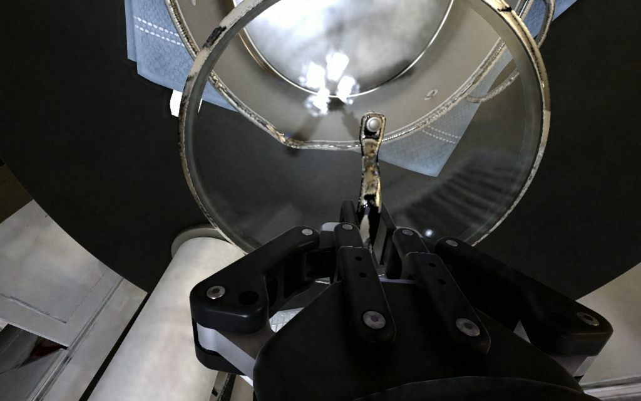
How far off is the point at (x=130, y=279) from the point at (x=564, y=292) (cm)? Leave out the unit. 88.1
the point at (x=81, y=12) further than 10 cm from cam
Reply YES or NO. YES
Tell me the distance from the viewpoint to the point at (x=544, y=341). In cm, please. Leave out the unit. 8.3
Tell me how far into the scene the point at (x=565, y=346) sits, measured from the camera. In cm, please. Leave out the unit. 8.0
Camera distance of the point at (x=153, y=109) (cm)? Leave out the unit. 35.2
What's the camera depth reading for the point at (x=130, y=279) (cm)? Leave out the unit. 57.0
Range to the point at (x=564, y=292) (cm)? Leave out the unit. 54.8
Tell me the distance between the camera and the point at (x=563, y=292). In cm, please. Leave out the unit. 55.0
